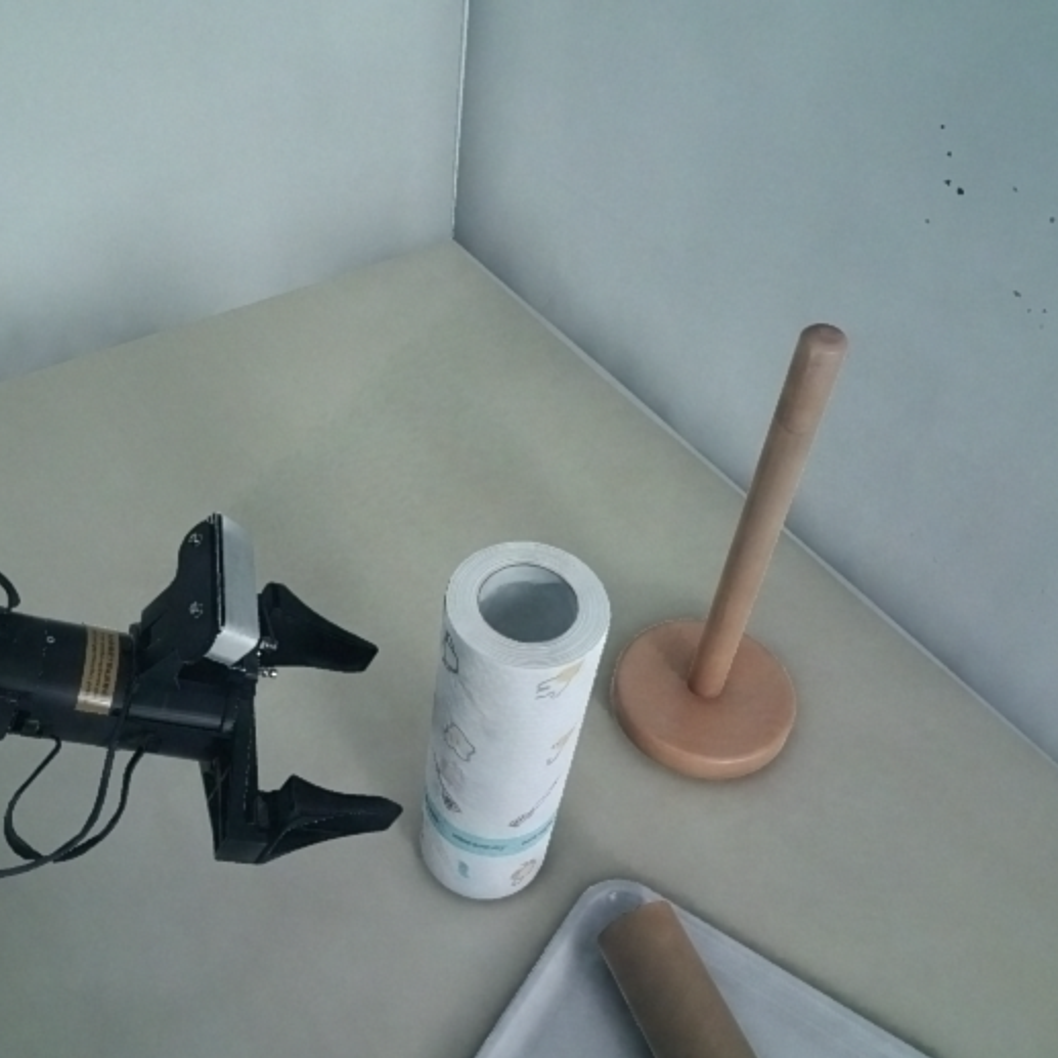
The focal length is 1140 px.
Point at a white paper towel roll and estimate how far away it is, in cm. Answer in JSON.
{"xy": [492, 682], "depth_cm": 53.7}
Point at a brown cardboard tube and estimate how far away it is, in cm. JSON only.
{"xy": [651, 932], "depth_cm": 64.5}
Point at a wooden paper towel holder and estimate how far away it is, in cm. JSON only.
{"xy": [707, 731], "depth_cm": 77.8}
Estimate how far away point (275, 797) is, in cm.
54.3
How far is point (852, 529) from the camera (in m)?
0.882
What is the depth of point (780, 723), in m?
0.785
